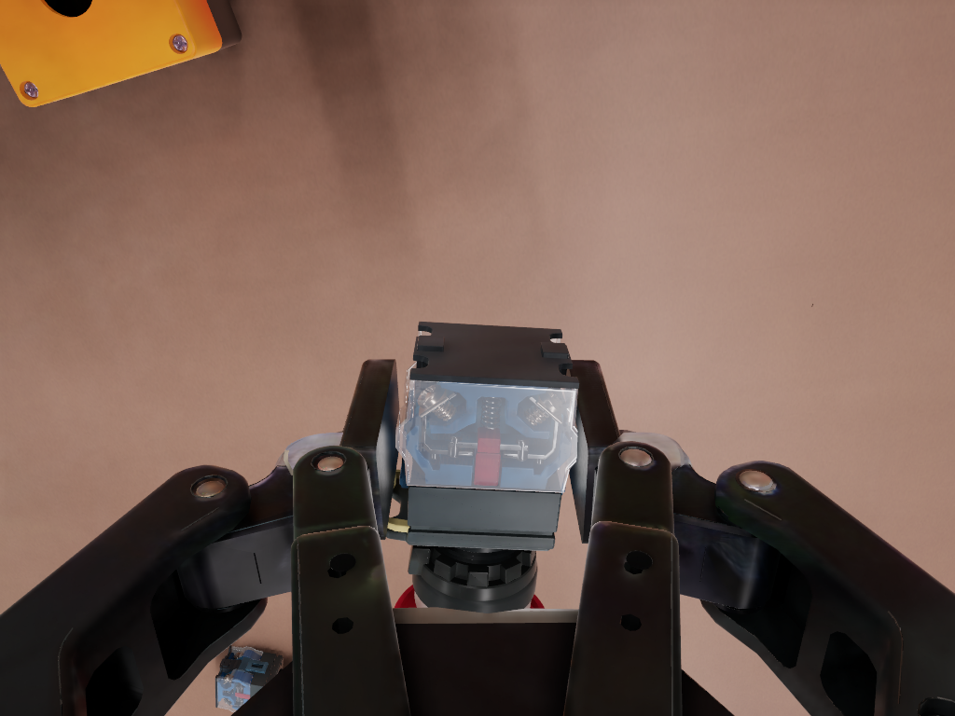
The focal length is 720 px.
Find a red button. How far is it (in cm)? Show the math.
Position in the image: (512, 418)
Endpoints: (401, 461), (567, 476)
Apparent span = sqrt((567 - 401)**2 + (476 - 461)**2) = 167 px
Real span ~ 3.3 cm
Depth = focal length * real span / apparent span = 720 * 3.3 / 167 = 14.2 cm
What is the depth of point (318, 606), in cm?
8.7
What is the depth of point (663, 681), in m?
0.08
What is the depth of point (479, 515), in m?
0.15
